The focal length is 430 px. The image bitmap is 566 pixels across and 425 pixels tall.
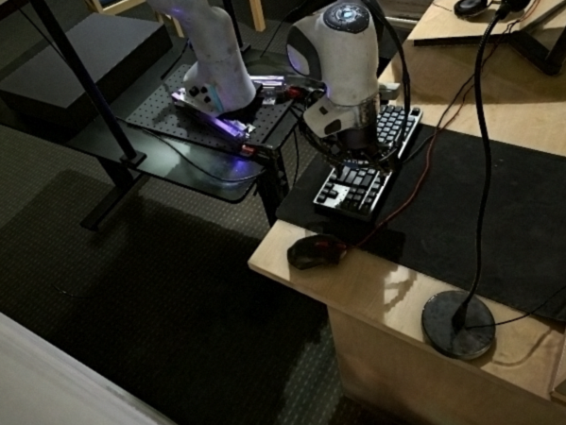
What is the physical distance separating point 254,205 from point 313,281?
1.191m

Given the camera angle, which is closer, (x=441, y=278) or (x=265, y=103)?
(x=441, y=278)

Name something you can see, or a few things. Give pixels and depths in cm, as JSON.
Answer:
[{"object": "black gooseneck stand", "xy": [460, 314], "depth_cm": 69.4}]

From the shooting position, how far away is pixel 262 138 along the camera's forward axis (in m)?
1.156

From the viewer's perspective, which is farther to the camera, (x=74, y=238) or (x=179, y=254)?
(x=74, y=238)

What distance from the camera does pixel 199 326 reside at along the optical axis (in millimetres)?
1670

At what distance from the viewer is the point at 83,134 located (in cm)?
131.7

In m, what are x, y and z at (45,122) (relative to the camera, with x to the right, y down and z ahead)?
(-0.762, -0.290, 1.391)

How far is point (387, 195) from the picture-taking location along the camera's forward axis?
943 millimetres

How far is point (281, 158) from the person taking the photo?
1384mm

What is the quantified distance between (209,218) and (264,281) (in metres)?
0.499

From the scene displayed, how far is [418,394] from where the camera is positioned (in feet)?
3.343

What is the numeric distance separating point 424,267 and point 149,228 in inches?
59.25

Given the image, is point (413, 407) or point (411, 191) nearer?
point (411, 191)

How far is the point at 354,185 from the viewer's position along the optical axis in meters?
0.936

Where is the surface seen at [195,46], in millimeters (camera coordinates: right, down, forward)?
(-213, -403, 1050)

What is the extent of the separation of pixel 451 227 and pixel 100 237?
1.684 metres

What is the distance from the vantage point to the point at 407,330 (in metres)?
0.754
